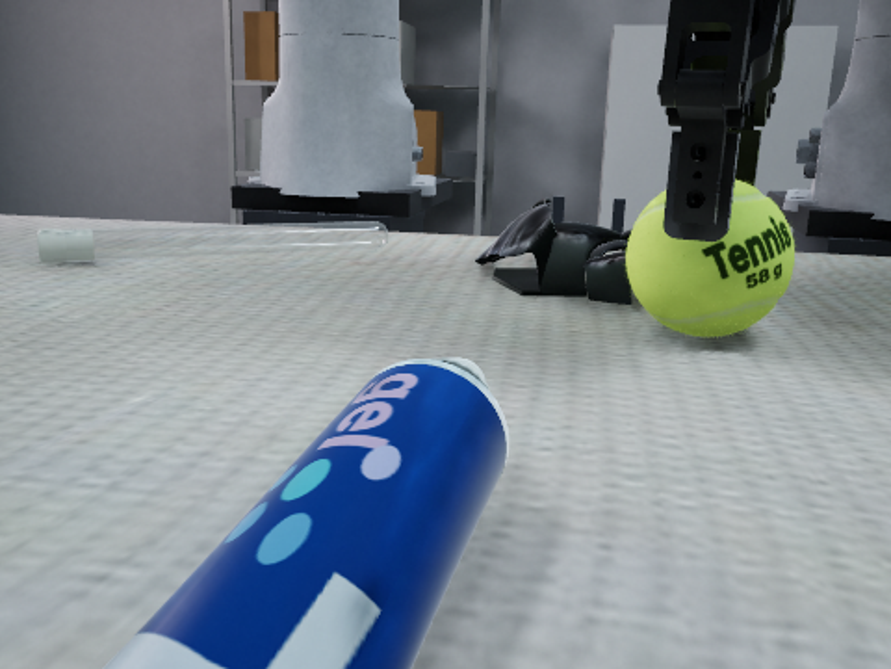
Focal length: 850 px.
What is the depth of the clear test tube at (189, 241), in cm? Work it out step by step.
True size ≈ 19.0 cm
Edge pixels: (66, 245), (387, 236)
Size in the image = √((387 - 66)² + (245 - 236)²) = 321 px
Distance = focal length × true size / size in the image = 850 × 19.0 / 321 = 50.3 cm
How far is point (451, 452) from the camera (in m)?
0.151
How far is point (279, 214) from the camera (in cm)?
77.0
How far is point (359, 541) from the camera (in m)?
0.120
